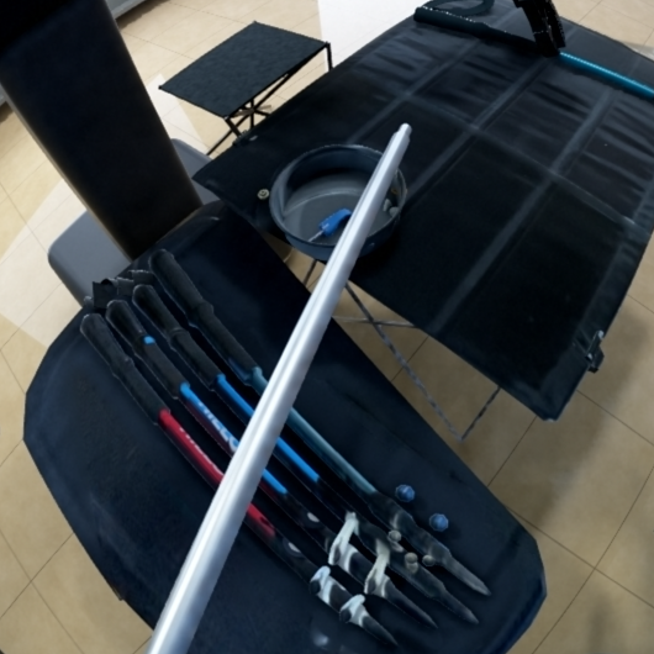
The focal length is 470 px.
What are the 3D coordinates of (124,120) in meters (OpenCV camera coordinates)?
(-0.305, -0.300, 0.611)

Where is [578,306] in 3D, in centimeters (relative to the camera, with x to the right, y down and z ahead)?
(27.9, -2.0, 47.6)

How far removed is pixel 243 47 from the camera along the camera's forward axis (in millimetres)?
1087

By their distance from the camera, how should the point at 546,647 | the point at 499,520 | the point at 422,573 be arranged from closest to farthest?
the point at 422,573 → the point at 499,520 → the point at 546,647

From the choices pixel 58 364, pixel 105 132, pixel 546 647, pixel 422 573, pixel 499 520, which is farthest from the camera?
pixel 546 647

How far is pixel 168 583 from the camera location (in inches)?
19.40

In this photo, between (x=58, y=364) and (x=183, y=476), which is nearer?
(x=183, y=476)

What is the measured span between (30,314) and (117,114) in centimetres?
91.8

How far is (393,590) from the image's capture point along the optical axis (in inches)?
17.62

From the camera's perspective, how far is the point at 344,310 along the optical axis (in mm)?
1113

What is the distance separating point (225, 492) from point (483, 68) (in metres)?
0.749

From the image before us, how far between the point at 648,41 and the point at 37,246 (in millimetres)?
2573

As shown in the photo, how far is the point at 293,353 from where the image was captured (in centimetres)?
22.0

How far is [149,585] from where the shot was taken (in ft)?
1.618

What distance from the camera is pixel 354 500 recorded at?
512 millimetres

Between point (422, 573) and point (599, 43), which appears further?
point (599, 43)

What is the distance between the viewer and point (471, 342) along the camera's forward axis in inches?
18.81

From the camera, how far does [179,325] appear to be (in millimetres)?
615

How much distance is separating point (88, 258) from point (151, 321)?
0.496m

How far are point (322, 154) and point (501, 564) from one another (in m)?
0.533

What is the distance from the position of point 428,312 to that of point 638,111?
522 millimetres

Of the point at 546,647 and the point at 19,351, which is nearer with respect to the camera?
the point at 546,647

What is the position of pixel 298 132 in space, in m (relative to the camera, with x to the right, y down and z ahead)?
(-0.044, -0.279, 0.641)
